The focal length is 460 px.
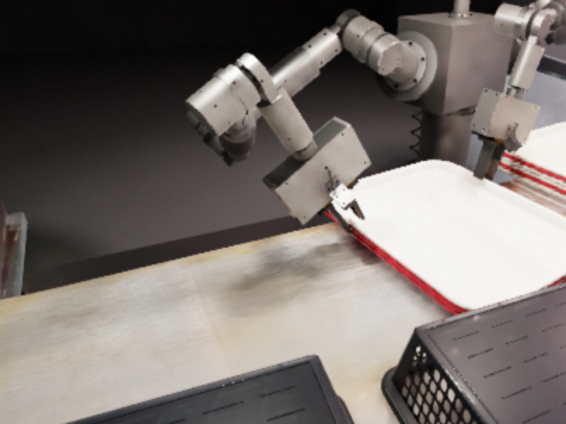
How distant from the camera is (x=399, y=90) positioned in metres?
1.11

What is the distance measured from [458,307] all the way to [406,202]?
32.8 centimetres

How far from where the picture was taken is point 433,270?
0.68 m

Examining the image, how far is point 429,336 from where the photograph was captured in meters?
0.46

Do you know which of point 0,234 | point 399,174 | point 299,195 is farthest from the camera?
point 0,234

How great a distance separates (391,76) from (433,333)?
0.75 metres

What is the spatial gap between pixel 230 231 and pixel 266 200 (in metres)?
0.35

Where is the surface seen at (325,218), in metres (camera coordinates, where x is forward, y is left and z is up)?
(2.435, -0.237, -0.038)

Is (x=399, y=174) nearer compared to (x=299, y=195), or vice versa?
(x=299, y=195)

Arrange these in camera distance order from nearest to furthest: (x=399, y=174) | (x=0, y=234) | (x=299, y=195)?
(x=299, y=195)
(x=399, y=174)
(x=0, y=234)

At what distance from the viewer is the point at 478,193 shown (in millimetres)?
892

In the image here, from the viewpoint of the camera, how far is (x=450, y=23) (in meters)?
1.09

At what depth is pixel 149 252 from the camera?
228.1cm

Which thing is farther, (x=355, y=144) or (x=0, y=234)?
(x=0, y=234)

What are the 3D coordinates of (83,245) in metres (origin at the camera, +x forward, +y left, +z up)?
(2.378, 0.896, -0.164)

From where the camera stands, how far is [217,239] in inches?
91.82

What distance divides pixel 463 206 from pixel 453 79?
434mm

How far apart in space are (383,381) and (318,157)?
0.33 metres

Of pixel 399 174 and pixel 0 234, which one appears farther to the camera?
pixel 0 234

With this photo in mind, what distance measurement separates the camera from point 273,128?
64.0 centimetres

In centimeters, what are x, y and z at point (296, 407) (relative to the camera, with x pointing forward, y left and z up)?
(39.8, -1.3, -17.2)

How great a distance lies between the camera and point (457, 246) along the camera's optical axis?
73.2 cm

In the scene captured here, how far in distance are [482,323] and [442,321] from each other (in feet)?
0.15
